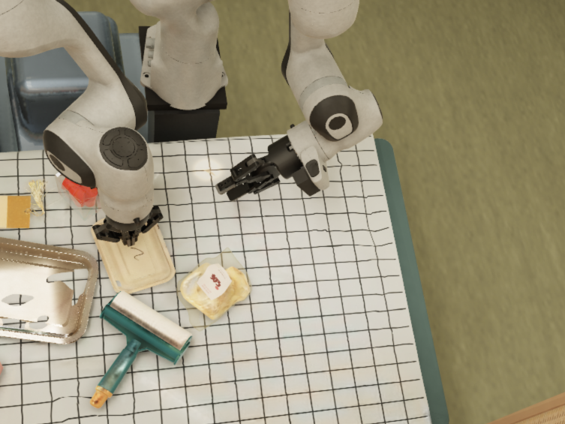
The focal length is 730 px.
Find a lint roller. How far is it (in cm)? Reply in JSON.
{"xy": [163, 340], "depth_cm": 135.8}
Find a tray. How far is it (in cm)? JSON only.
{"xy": [14, 263], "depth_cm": 138.2}
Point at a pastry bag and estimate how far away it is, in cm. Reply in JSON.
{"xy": [222, 274], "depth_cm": 142.9}
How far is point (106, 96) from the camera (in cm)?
114.8
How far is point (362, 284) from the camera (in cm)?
154.4
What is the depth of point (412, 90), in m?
2.682
